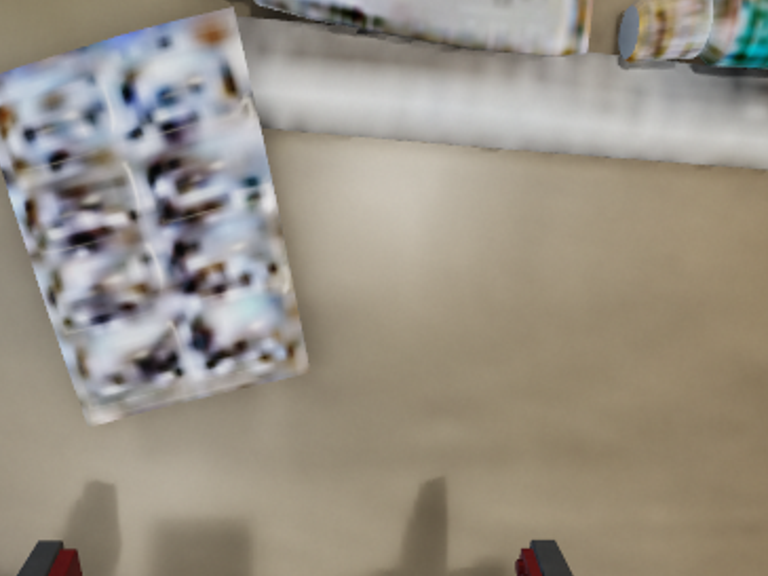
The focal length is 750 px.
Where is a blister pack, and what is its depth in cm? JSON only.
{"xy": [138, 264], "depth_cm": 20.3}
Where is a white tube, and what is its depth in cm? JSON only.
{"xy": [766, 32], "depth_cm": 18.4}
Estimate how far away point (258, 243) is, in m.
0.200
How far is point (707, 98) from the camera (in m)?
0.199
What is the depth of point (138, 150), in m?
0.199
